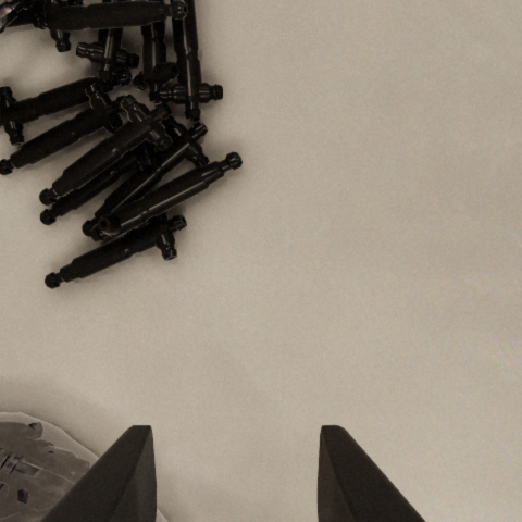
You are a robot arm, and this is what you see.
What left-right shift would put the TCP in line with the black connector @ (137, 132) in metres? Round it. left by 0.03 m
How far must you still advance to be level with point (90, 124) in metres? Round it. about 0.18 m
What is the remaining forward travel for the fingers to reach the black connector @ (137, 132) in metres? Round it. about 0.16 m
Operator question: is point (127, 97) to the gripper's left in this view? yes
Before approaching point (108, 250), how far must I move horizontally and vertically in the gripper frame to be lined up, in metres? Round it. left by 0.05 m; down by 0.05 m
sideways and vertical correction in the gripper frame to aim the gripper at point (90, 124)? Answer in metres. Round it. left by 0.05 m; down by 0.01 m
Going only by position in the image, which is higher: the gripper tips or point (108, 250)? point (108, 250)
